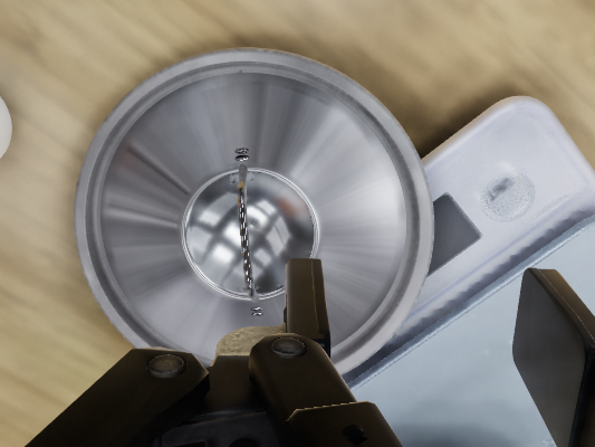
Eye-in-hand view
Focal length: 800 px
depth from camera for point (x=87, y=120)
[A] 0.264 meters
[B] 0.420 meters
[A] 0.264 meters
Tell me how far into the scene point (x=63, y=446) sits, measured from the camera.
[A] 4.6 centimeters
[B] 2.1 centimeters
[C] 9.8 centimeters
[C] 9.8 centimeters
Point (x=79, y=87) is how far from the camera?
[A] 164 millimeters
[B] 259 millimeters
[B] 259 millimeters
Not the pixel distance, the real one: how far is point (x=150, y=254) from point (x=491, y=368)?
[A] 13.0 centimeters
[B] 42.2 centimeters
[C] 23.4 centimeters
[A] 13.0 centimeters
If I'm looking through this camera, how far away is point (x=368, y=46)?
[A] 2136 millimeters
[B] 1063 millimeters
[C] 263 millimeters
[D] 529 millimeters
[C] 263 millimeters
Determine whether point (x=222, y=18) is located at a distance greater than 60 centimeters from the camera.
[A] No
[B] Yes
[A] No
